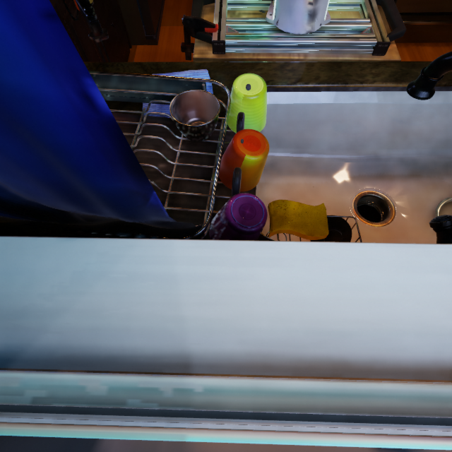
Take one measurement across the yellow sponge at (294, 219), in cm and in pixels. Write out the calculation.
Actual span: about 11.7 cm
Endpoints: (269, 217), (327, 222)
Apparent span = sqrt((327 - 269)^2 + (222 - 217)^2) = 58 px
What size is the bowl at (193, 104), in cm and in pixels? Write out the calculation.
Actual span: about 9.1 cm
Endpoints: (188, 139), (199, 89)
Apparent span = sqrt((199 - 188)^2 + (139 - 89)^2) = 51 px
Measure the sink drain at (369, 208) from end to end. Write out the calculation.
Actual span: about 11.4 cm
Endpoints: (352, 208), (394, 208)
Apparent span = 394 - 352 = 42 px
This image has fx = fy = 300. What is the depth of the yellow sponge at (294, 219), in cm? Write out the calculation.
Depth = focal length * actual span / apparent span = 300 * 11.7 / 58 = 60.5 cm
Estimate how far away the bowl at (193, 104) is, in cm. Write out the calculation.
Depth = focal length * actual span / apparent span = 300 * 9.1 / 51 = 53.5 cm
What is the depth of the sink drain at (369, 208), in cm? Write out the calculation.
Depth = focal length * actual span / apparent span = 300 * 11.4 / 42 = 81.4 cm
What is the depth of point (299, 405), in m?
0.156
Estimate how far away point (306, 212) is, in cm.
60.8
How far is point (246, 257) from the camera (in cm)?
21.7
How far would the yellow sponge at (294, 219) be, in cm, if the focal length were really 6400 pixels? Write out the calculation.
Depth = focal length * actual span / apparent span = 6400 * 11.7 / 58 = 1291.0 cm
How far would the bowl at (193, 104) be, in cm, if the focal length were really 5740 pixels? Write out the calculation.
Depth = focal length * actual span / apparent span = 5740 * 9.1 / 51 = 1024.2 cm
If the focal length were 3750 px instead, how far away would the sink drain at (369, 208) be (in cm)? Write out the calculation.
Depth = focal length * actual span / apparent span = 3750 * 11.4 / 42 = 1017.9 cm
